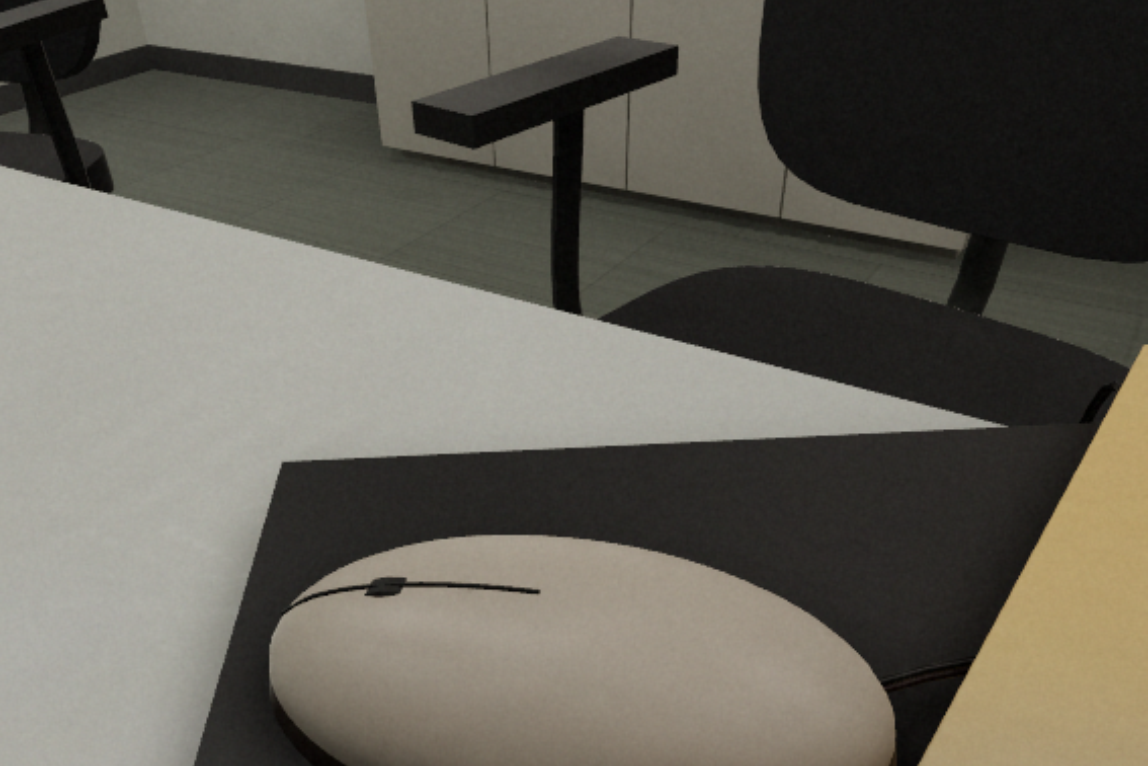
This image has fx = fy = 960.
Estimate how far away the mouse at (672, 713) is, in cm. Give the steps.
Real span: about 10.7 cm
Opposite edges: (269, 663), (894, 741)
Span in pixels = sqrt((894 - 269)^2 + (741 - 663)^2) = 630 px
Depth = focal length * real span / span in pixels = 960 * 10.7 / 630 = 16.3 cm
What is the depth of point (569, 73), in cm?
81.1
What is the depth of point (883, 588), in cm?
20.0
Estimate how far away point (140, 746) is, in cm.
19.9
